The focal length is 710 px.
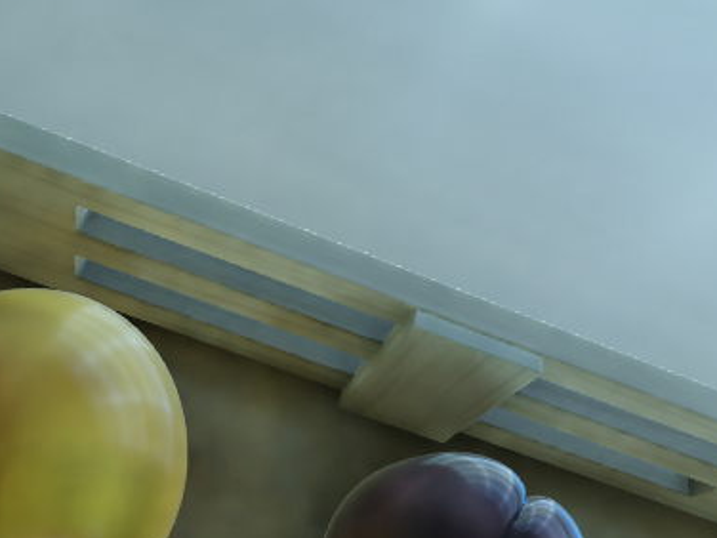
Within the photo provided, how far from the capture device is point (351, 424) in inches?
7.28

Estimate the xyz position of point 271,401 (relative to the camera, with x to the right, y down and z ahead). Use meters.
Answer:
(-0.022, 0.034, 0.181)

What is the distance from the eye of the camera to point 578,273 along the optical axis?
24.8 centimetres

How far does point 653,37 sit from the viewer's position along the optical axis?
345mm

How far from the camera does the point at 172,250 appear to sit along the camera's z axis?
0.158m

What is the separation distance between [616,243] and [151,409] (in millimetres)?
198

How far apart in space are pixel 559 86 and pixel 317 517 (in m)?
0.210

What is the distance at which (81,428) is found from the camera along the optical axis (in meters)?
0.104

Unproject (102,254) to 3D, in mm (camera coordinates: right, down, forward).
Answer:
(-57, -3, 158)

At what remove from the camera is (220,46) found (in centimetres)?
24.5

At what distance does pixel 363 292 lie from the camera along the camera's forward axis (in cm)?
14.8

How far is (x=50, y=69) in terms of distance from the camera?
21.6cm
